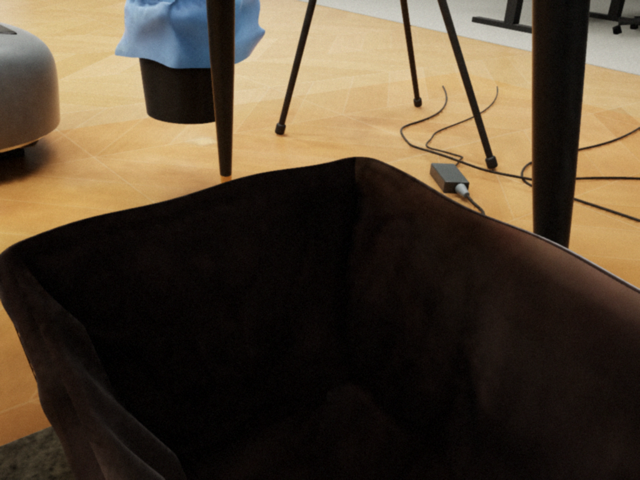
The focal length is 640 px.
the surface at column 178, row 65–the black power adapter at column 459, row 183 distance: 0.66 m
est. distance the surface at column 440, row 126 to the surface at column 64, row 77: 1.29 m
the black power adapter at column 459, row 183 depth value: 1.46 m
depth reading for the surface at column 0, row 131: 1.31 m
farther item, the surface at column 178, row 65 vs the surface at column 134, row 428: the surface at column 178, row 65
camera range to the surface at column 440, row 126: 1.95 m
farther one between the surface at column 64, row 77 and the surface at column 514, row 165: the surface at column 64, row 77
